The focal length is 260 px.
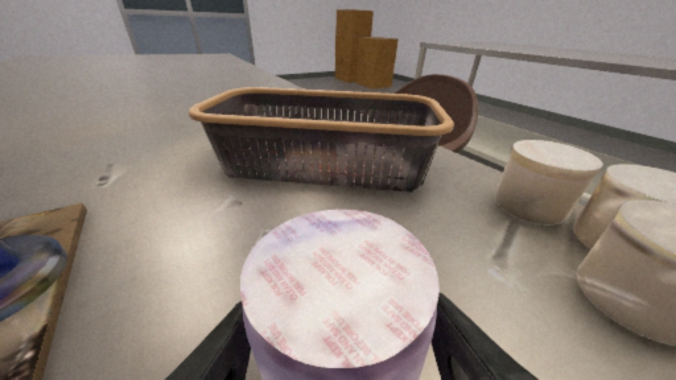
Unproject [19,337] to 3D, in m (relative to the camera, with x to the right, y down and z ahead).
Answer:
(-0.176, 0.081, 0.142)

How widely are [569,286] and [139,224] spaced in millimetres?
349

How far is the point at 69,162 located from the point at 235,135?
242mm

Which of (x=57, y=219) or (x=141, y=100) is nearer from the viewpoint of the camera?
(x=57, y=219)

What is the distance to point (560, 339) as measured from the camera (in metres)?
0.153

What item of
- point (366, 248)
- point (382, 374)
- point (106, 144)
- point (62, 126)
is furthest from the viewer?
point (62, 126)

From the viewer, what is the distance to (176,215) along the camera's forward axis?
24.3 centimetres

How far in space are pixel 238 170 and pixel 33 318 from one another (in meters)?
0.187

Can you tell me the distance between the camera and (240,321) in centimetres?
8.4

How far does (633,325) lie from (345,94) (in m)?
0.333

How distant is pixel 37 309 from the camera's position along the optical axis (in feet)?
0.509

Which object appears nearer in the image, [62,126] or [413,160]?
[413,160]

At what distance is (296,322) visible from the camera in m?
0.066

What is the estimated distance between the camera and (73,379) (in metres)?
0.132

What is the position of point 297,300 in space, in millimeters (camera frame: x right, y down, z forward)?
(-11, 31, 72)

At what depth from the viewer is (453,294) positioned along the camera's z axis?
0.583 feet

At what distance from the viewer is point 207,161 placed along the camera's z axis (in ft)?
1.115
